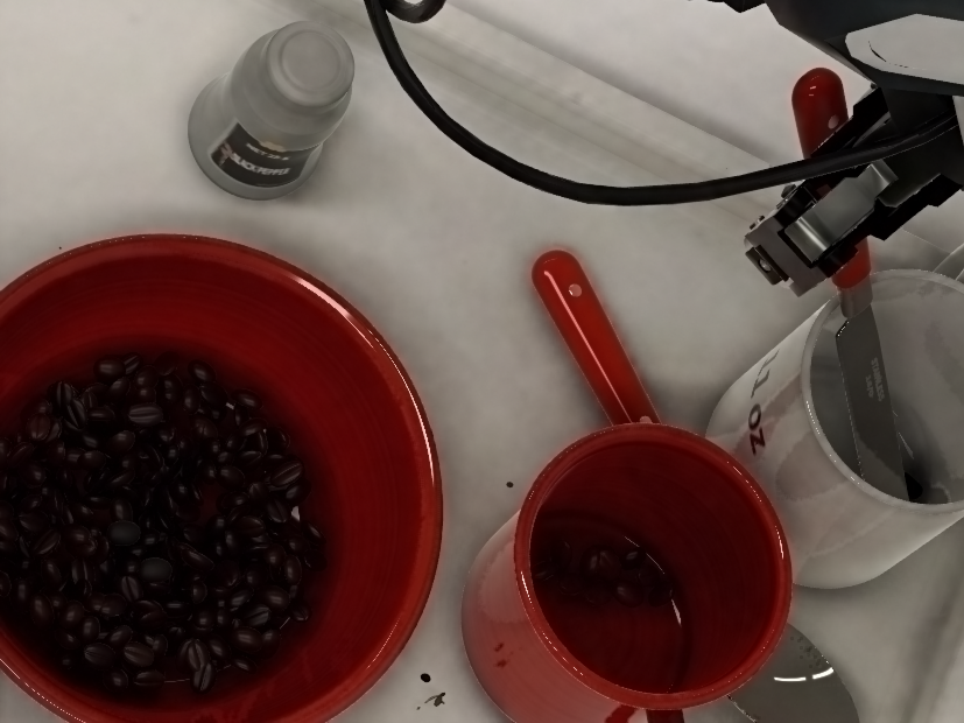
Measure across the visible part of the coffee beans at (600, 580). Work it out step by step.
Physical span ≈ 2.1 cm
Edges: (599, 606), (603, 544)
Span in the image = √((603 − 599)² + (606 − 544)²) = 62 px
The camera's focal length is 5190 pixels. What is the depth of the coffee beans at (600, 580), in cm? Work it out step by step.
Distance = focal length × physical span / span in the image = 5190 × 2.1 / 62 = 175.8 cm
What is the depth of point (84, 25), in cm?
168.6
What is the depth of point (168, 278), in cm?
162.1
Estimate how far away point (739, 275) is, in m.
1.74
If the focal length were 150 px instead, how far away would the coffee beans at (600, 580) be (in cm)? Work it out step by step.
Distance = focal length × physical span / span in the image = 150 × 2.1 / 62 = 5.1 cm
